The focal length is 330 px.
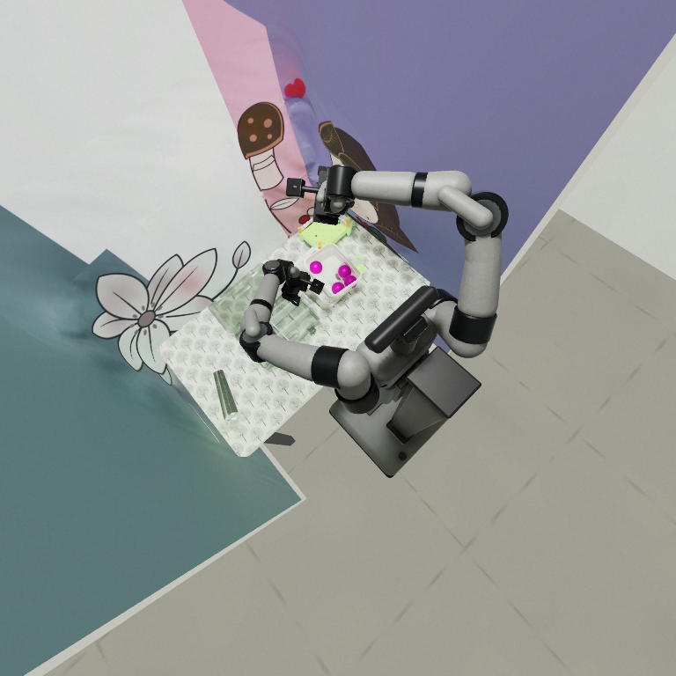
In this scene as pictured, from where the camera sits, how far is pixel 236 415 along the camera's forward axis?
120.0 cm

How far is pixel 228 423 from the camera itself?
1186 millimetres

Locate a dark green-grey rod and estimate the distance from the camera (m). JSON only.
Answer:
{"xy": [227, 397], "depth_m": 1.224}

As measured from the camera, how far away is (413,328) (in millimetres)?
635

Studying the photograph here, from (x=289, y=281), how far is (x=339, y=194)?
0.50m

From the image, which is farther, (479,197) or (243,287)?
(243,287)

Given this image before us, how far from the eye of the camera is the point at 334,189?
656mm

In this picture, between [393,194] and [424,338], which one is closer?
[393,194]

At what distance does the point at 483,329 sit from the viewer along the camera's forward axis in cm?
67.7

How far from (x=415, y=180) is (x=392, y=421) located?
1236 millimetres

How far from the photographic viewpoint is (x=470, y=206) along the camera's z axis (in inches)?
22.62

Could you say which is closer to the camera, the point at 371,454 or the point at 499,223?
the point at 499,223

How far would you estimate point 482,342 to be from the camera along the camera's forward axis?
694mm

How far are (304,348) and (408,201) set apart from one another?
0.36m

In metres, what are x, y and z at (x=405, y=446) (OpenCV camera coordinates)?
(0.340, 0.548, 1.650)

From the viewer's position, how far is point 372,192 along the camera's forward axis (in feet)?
2.11

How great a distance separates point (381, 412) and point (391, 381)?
0.99m

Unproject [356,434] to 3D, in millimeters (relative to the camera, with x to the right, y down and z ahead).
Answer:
(98, 500, 1696)
